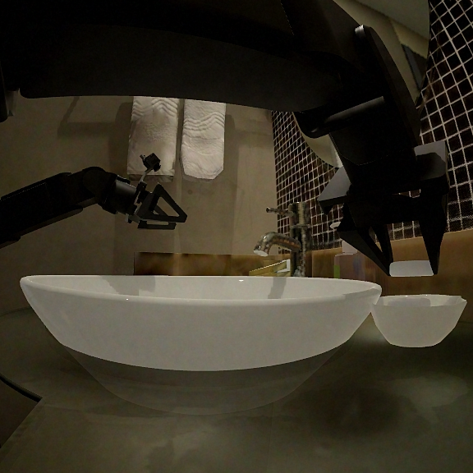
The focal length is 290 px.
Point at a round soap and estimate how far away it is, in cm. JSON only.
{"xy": [406, 266], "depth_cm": 19.9}
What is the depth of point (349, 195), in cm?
18.6
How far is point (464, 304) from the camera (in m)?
0.161
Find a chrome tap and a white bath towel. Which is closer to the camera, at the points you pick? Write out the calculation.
Chrome tap: pixel (303, 213), depth ≈ 55.6 cm
White bath towel: pixel (198, 147), depth ≈ 73.1 cm
Comparison: 55.6 < 73.1
Answer: chrome tap
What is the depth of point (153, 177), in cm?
74.4
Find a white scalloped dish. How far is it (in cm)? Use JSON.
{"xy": [426, 333], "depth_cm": 16.9}
